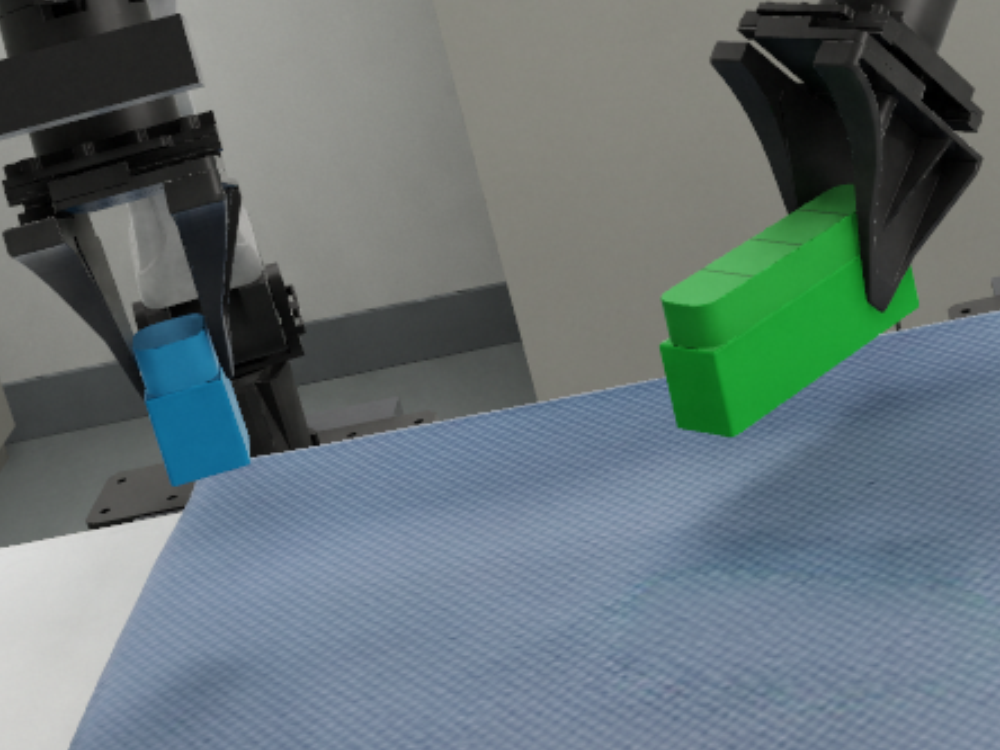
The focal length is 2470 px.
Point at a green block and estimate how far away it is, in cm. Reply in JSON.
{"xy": [730, 363], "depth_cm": 100.1}
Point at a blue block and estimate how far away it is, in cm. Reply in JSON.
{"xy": [208, 447], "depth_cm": 98.4}
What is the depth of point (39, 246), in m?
0.900
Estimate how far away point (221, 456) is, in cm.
98.6
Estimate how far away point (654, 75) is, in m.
2.861
